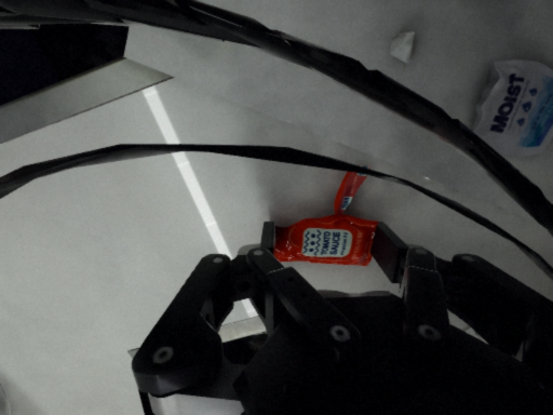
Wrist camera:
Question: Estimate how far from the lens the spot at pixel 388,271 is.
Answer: 138 mm

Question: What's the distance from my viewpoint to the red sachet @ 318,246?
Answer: 162 mm

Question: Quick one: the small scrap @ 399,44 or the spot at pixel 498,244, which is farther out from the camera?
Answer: the spot at pixel 498,244

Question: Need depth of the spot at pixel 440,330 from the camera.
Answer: 71 mm

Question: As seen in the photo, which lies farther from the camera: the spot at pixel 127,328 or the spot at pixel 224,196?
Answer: the spot at pixel 127,328

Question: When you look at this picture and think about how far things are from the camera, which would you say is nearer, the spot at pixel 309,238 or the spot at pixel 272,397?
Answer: the spot at pixel 272,397

